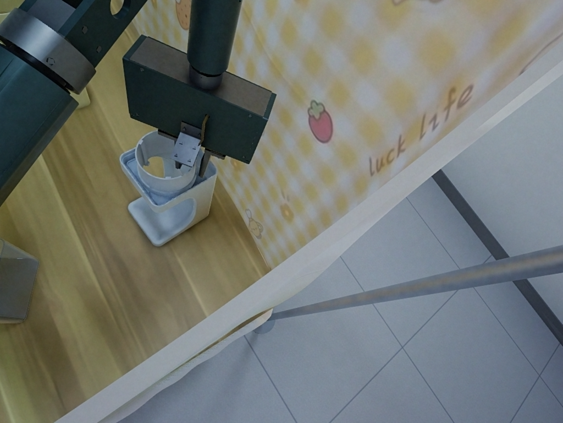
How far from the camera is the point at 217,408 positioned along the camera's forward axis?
1.174m

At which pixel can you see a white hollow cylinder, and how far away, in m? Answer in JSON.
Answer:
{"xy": [153, 144], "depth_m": 0.474}

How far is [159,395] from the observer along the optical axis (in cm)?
113.6

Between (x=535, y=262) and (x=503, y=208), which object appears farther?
(x=503, y=208)

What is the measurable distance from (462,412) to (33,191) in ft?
6.108

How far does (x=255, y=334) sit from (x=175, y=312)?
80.6 cm

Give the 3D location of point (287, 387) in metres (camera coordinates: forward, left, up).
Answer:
(1.270, -0.024, -0.724)

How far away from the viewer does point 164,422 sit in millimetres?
1111

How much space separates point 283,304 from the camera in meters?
1.388

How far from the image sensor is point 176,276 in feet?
1.976

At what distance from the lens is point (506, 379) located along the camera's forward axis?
5.197ft

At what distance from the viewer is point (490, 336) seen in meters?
1.648

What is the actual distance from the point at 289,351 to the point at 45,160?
44.05 inches

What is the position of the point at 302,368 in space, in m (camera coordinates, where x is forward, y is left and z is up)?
(1.314, -0.090, -0.669)

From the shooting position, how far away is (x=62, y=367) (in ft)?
1.648

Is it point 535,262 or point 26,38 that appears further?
point 535,262

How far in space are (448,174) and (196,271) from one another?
5.733 ft

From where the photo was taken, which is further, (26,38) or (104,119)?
(104,119)
